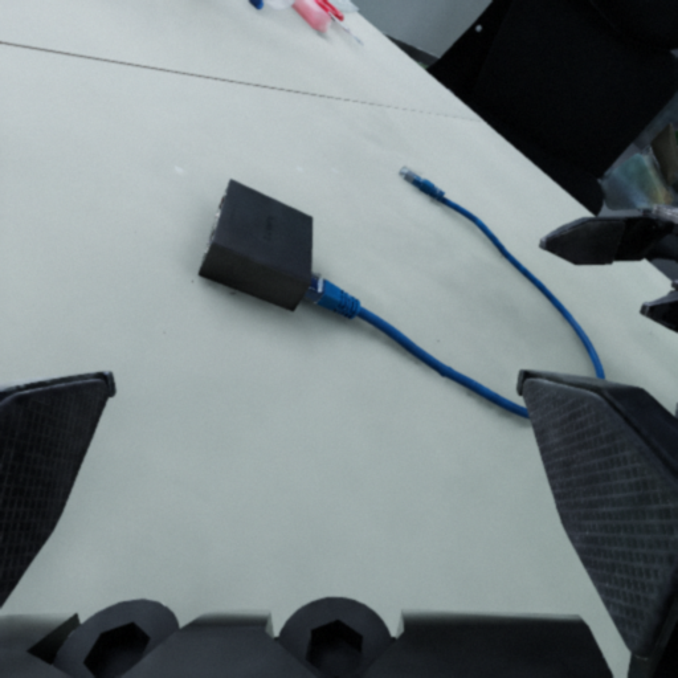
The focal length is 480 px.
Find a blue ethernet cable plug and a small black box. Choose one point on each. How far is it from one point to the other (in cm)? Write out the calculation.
Blue ethernet cable plug: at (325, 295), depth ≈ 22.2 cm
Small black box: at (266, 241), depth ≈ 21.1 cm
Difference in the image plane ≈ 3.4 cm
Depth difference = 22.2 − 21.1 = 1.1 cm
Distance = √(difference in the image plane² + depth difference²) = √(3.4² + 1.1²) = 3.6 cm
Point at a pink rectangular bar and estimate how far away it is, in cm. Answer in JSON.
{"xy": [310, 7], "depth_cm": 58.9}
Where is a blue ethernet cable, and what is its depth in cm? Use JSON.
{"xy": [498, 401], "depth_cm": 24.7}
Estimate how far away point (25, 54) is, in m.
0.248
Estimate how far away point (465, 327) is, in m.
0.291
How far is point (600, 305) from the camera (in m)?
0.450
